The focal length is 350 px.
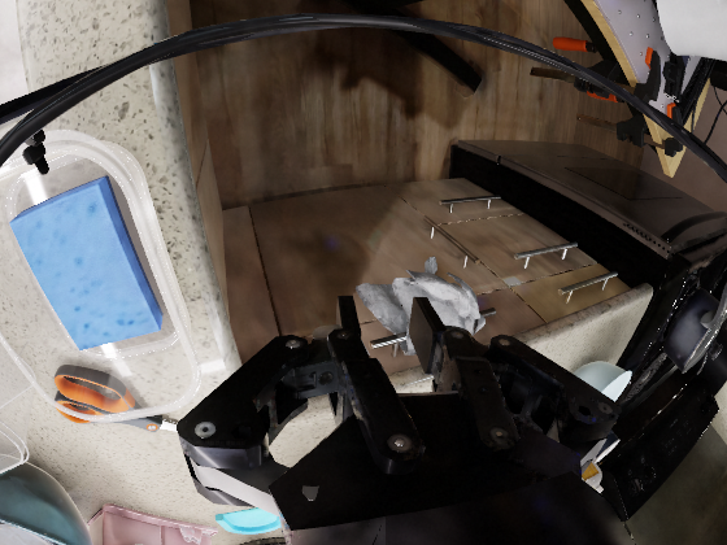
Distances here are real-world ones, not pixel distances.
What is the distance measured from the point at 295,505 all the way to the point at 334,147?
110.9cm

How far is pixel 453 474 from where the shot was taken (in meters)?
0.07

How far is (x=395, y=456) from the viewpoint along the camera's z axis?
0.07 m

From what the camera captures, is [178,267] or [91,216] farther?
[178,267]

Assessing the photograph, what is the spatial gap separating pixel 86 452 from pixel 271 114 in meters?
0.96

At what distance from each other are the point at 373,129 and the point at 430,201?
1.076ft

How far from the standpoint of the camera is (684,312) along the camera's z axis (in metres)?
0.55

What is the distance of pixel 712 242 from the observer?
1.908 ft

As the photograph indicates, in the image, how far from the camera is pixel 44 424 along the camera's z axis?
0.23m

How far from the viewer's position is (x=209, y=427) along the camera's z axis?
0.243 ft

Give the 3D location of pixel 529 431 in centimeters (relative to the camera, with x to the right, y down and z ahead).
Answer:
(4.9, 4.4, 8.6)

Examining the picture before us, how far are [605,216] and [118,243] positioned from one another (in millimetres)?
874

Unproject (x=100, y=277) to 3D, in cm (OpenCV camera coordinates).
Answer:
(-16.2, -0.1, 17.3)

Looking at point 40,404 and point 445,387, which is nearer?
point 445,387

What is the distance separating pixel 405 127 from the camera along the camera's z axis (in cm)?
112.0

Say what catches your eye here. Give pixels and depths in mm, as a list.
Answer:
- dark kitchen appliance (640,217): 628 mm
- large teal bowl (22,496): 180 mm
- blue sponge (123,302): 188 mm

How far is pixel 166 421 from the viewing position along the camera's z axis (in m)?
0.28

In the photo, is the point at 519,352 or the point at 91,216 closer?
the point at 519,352
